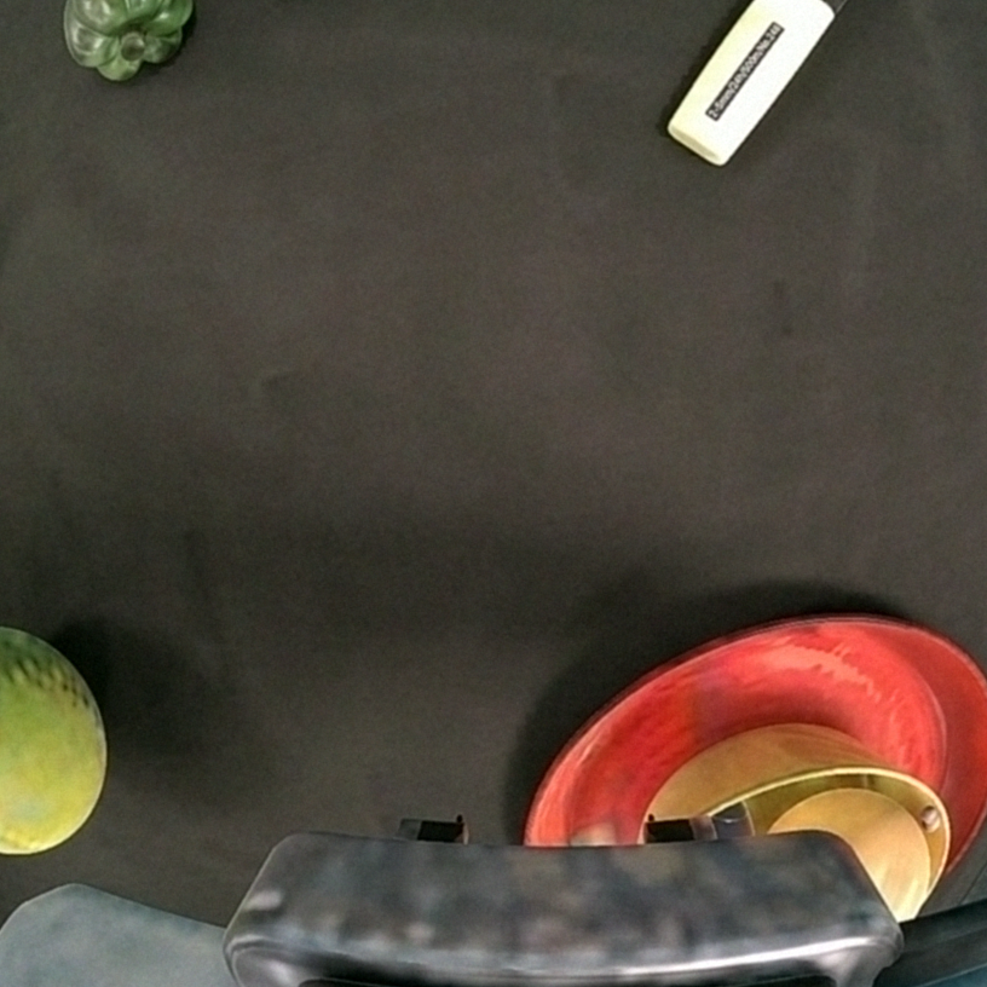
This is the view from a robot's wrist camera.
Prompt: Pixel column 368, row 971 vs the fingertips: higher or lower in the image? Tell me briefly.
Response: Pixel column 368, row 971 is lower in the image.

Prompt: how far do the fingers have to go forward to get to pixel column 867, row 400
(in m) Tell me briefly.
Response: Around 0.081 m to go.

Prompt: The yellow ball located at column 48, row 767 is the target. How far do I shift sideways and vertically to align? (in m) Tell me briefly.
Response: Approximately 0.179 m left and 0.024 m down.

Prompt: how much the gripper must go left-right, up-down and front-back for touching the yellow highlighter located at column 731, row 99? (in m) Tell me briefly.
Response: 0.051 m right, 0.183 m up and 0.069 m forward.

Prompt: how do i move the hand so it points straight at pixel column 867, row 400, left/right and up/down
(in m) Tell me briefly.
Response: Shift it 0.101 m right and 0.093 m up.

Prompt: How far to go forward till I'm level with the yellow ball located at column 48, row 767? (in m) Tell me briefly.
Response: I'd say 0.024 m.

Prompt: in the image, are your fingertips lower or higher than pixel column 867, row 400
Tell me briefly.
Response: In the image, the fingertips appear lower than pixel column 867, row 400.

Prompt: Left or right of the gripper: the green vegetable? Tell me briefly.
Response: Left, I think.

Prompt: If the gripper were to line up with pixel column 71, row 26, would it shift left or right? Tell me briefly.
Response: From what I can see, left.

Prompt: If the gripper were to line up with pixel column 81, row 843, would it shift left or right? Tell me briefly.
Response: Going by the photo, left.

